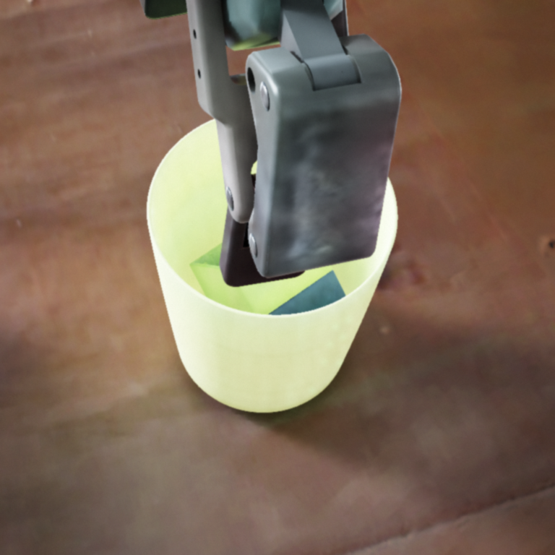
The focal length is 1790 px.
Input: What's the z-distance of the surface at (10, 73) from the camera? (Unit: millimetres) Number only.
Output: 671
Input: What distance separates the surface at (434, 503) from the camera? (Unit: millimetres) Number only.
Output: 589
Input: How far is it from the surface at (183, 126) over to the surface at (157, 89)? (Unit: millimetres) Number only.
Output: 20
